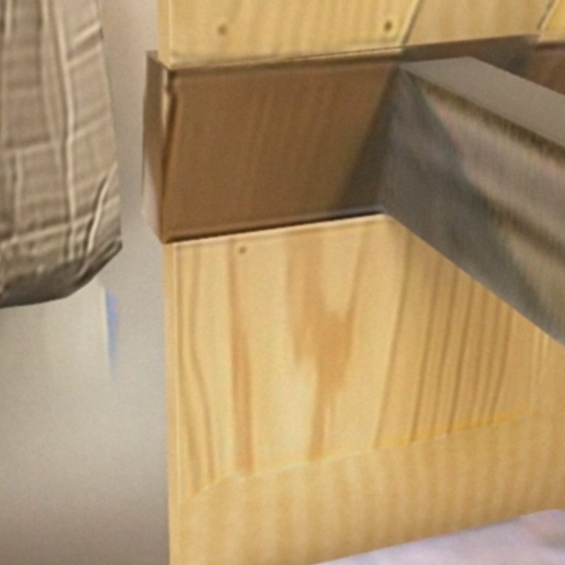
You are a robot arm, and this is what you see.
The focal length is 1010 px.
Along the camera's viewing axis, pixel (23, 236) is 43.1 cm out.
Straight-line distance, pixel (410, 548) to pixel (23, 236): 22.9 cm.
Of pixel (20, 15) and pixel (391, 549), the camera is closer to pixel (20, 15).
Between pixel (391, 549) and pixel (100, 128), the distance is 23.8 cm.
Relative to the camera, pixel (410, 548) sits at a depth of 47.6 cm.
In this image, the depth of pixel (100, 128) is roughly 45.5 cm.
